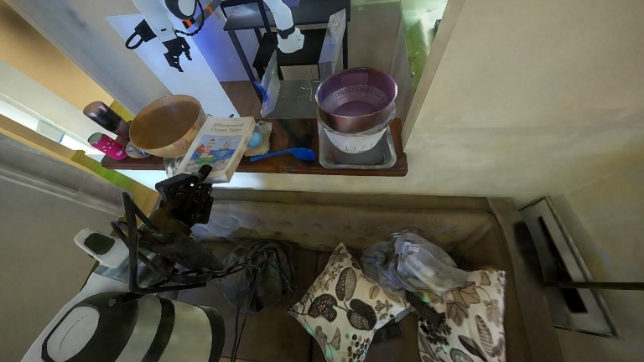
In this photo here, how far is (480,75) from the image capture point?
483 millimetres

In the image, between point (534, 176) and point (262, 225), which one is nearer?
point (534, 176)

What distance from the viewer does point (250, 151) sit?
32.57 inches

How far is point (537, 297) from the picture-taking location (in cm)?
82.4

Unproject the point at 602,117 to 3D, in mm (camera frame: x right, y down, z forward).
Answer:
(751, -170, 558)

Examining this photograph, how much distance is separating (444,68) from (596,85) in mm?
356

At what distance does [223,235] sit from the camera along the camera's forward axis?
1.303 meters

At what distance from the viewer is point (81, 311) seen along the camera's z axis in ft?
0.753

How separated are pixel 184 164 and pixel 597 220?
1435mm

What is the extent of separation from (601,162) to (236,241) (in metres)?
1.680

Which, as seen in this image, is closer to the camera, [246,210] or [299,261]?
[246,210]

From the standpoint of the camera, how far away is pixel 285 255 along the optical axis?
113.4 cm

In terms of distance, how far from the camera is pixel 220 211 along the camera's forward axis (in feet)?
3.686

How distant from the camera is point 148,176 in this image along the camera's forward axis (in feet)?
3.822

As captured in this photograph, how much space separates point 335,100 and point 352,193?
1.816 feet

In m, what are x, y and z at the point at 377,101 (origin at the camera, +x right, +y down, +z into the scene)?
(0.192, -0.272, 0.715)

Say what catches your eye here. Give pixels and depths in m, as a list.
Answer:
- wooden bowl (174, 126): 0.903 m
- patterned pillow (334, 297): 0.926 m
- white book (212, 141): 0.494 m
- purple metallic container (356, 98): 0.745 m
- crumpled grey cloth (423, 268): 0.973 m

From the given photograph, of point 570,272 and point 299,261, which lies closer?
point 570,272
